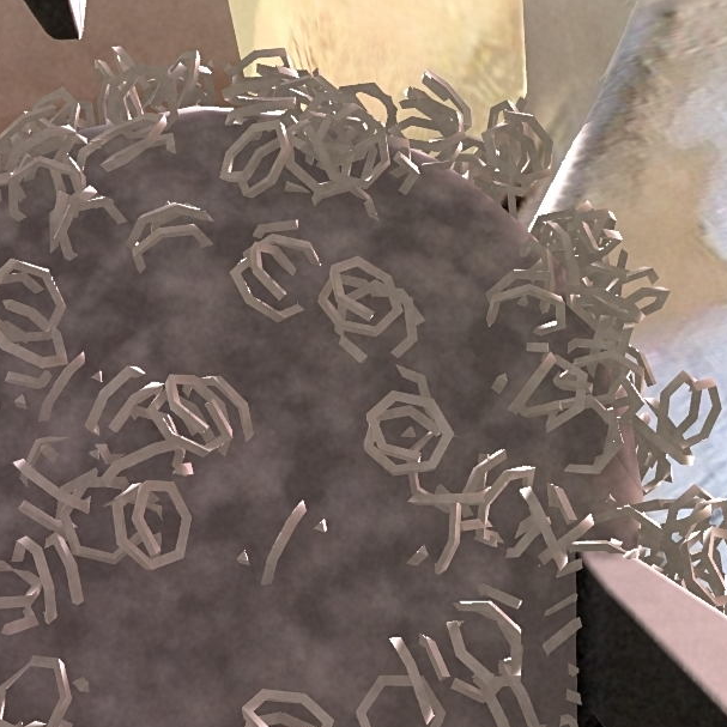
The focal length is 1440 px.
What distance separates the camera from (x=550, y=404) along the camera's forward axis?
0.342 ft

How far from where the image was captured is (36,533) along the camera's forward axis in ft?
0.320

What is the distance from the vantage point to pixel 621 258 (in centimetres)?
12.4

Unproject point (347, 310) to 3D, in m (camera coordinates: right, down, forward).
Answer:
(-0.001, -0.004, 0.104)

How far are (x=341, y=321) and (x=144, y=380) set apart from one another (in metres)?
0.015

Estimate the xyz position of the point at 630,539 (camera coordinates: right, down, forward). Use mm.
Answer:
(20, 13, 108)

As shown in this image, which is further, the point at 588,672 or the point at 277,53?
the point at 277,53

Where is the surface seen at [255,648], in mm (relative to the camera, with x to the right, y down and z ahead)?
(-7, 19, 96)

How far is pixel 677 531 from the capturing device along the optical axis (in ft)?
0.367

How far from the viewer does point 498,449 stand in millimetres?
103

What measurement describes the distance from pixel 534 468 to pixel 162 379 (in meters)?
0.027

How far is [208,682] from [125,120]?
0.154 ft

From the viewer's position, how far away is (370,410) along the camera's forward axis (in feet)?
0.321

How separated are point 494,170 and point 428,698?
0.046m

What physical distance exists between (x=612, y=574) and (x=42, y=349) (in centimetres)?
4.3

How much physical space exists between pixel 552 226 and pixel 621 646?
0.035m

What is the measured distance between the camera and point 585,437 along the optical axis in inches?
4.22

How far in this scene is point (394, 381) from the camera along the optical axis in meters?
0.103

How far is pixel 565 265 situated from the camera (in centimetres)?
11.4

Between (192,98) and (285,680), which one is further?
(192,98)
